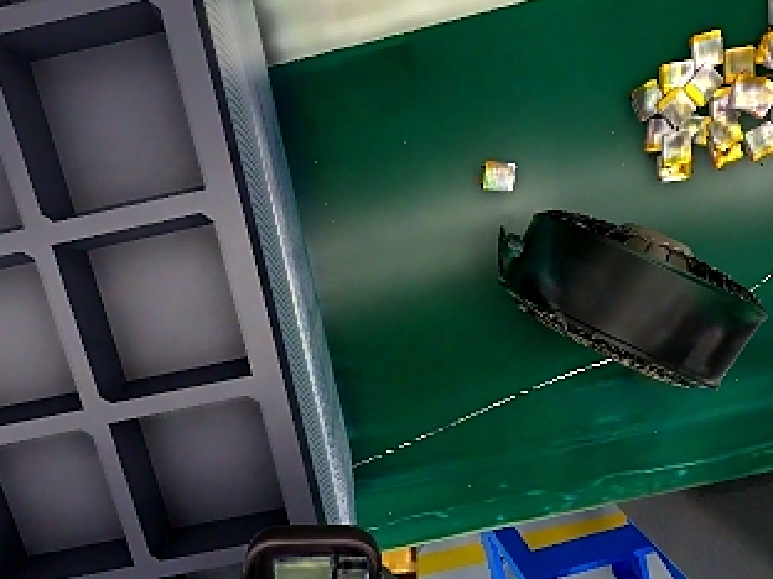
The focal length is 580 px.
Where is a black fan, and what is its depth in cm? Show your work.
Location: (583, 256)
Edge pixels: (500, 228), (743, 350)
Apparent span = √((743 - 500)² + (350 - 228)²) = 272 px
True span ≈ 13.6 cm
Depth = focal length · true span / apparent span = 580 · 13.6 / 272 = 29.0 cm
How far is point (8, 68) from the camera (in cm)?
16.5
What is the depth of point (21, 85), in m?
0.169
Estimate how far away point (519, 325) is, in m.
0.380
